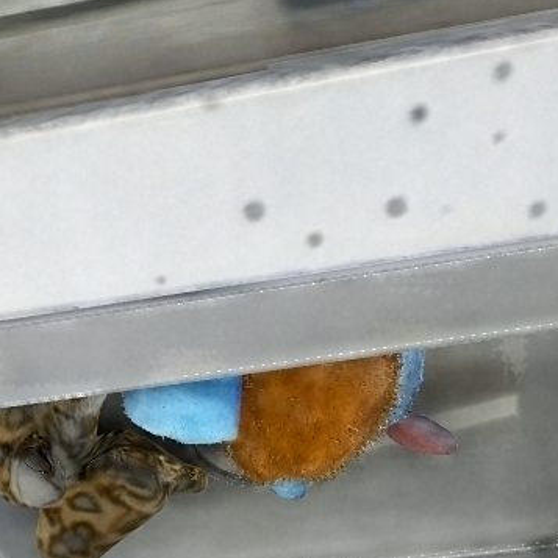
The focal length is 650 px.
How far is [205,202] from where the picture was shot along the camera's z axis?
0.288 feet

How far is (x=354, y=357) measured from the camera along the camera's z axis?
96 millimetres

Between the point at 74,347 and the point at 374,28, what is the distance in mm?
67

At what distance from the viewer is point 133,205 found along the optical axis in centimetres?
8.8

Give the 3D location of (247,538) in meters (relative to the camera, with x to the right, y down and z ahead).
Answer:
(-0.011, 0.092, 0.220)

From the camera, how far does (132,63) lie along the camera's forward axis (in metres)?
0.117

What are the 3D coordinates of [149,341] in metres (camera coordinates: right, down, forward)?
(-0.019, 0.009, 0.095)

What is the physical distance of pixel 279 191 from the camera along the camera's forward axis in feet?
0.286

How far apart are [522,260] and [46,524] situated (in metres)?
0.154

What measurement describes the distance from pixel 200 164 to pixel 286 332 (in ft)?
0.086

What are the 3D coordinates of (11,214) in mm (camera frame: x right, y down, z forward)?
(-35, -8, 88)

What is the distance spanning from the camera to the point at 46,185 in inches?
3.40

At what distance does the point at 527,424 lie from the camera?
0.639ft

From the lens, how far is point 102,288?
0.308 ft

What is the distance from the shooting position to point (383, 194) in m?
0.088

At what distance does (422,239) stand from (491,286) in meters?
0.012
